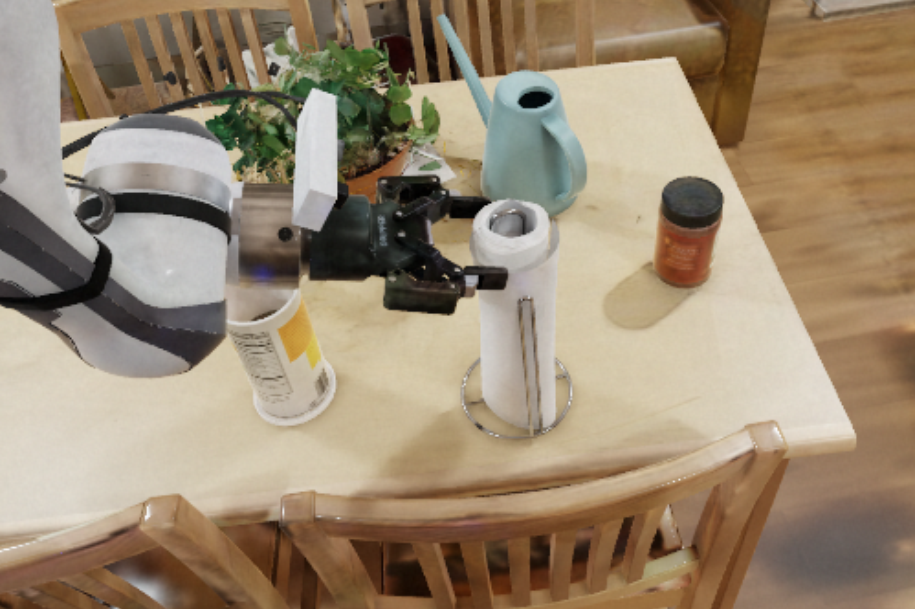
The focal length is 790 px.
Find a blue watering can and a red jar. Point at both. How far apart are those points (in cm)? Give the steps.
Blue watering can: at (529, 140), depth ≈ 103.3 cm
Red jar: at (686, 255), depth ≈ 95.5 cm
Gap across the image ≈ 23.7 cm
Depth gap = 103.3 - 95.5 = 7.8 cm
Straight-line distance = √(gap across the image² + depth gap²) = √(23.7² + 7.8²) = 25.0 cm
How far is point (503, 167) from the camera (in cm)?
107.2
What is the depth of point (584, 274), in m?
1.03
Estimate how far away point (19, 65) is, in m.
0.34
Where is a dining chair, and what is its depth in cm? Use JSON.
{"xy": [563, 573], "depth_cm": 87.5}
